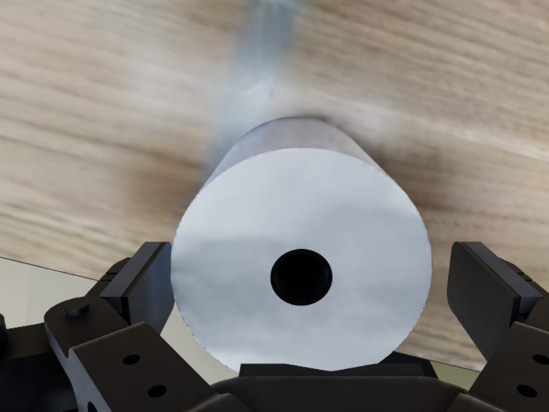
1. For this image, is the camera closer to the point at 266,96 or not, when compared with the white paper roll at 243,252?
no
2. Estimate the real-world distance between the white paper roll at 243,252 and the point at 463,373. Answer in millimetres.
1333 millimetres
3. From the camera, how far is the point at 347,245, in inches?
4.4 inches
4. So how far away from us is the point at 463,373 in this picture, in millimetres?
1234 millimetres
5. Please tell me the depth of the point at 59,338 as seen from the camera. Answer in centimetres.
8.1 centimetres
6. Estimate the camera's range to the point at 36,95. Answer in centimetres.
18.3 centimetres
